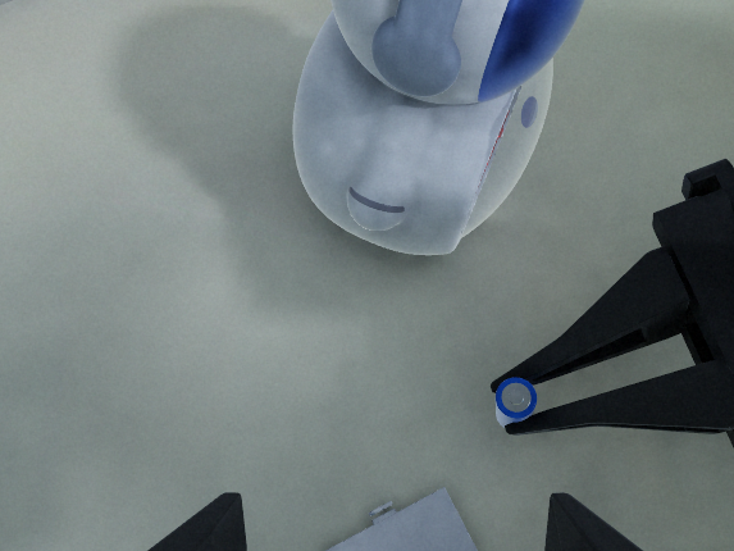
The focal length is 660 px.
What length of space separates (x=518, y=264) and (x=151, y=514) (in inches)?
8.16

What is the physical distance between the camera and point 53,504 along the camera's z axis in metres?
0.282

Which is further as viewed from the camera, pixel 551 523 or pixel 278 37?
pixel 278 37

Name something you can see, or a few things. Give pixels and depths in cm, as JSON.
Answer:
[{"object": "blue battery", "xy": [510, 394], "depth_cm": 22.5}]

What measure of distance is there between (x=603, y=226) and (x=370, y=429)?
0.542 ft

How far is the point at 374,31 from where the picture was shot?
0.206m

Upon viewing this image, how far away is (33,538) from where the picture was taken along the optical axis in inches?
10.88

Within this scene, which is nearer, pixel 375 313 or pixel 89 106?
pixel 375 313

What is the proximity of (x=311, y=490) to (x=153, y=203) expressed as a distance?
169 mm

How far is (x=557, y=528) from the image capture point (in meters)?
0.103

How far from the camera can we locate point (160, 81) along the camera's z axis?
0.382 m

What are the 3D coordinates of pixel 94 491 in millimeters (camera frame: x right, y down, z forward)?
(-116, 92, 285)

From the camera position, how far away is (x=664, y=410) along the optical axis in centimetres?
20.1

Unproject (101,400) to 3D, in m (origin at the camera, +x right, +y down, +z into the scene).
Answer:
(-0.120, 0.057, 0.302)

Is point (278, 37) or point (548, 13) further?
point (278, 37)

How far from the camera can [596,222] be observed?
0.348m

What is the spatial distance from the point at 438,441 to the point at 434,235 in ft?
0.311

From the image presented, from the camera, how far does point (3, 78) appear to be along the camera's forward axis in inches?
14.97
